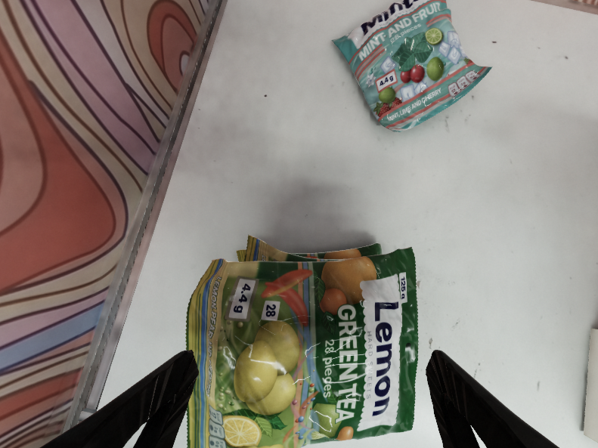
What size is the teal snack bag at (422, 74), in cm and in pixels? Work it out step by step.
Physical size ≈ 12.9 cm
Opposite edges: (384, 11), (444, 109)
Size in pixels = √((444 - 384)² + (109 - 11)²) = 115 px
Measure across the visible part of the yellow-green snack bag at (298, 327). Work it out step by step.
Physical size ≈ 11.6 cm
Opposite edges: (295, 262), (306, 444)
Size in pixels = √((306 - 295)² + (444 - 262)²) = 182 px
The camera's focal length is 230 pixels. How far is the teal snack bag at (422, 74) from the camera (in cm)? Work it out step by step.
Distance from the camera = focal length × physical size / size in pixels = 230 × 12.9 / 115 = 25.8 cm
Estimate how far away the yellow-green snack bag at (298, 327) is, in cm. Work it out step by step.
Distance from the camera = focal length × physical size / size in pixels = 230 × 11.6 / 182 = 14.7 cm
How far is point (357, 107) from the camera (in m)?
0.282
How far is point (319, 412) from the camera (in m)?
0.139
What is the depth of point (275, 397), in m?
0.129
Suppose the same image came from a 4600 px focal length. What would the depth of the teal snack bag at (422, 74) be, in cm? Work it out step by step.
Distance from the camera = focal length × physical size / size in pixels = 4600 × 12.9 / 115 = 516.0 cm
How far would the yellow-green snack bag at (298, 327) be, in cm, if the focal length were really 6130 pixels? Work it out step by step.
Distance from the camera = focal length × physical size / size in pixels = 6130 × 11.6 / 182 = 390.7 cm
